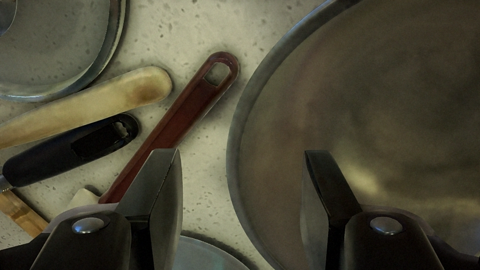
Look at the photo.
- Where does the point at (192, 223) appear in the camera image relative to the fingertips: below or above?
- Below.
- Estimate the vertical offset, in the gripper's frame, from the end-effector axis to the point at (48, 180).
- 9.0 centimetres down.
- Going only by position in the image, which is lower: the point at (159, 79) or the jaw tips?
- The jaw tips.
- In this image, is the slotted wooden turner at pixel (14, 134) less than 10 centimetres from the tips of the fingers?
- No.
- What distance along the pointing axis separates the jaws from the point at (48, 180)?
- Around 21.2 centimetres.
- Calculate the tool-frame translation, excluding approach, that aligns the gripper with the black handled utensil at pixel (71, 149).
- 11.3 centimetres to the left / 4.9 centimetres down.
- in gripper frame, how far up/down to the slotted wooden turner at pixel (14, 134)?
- 4.0 centimetres down.
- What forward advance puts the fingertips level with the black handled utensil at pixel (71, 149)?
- Around 16.9 centimetres.
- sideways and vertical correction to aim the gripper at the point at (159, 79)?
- 4.7 centimetres to the left / 0.2 centimetres up.
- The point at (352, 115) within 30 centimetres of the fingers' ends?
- Yes.
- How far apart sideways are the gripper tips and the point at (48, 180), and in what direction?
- 15.3 centimetres to the left.
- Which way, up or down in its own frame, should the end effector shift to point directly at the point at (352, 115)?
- Down.
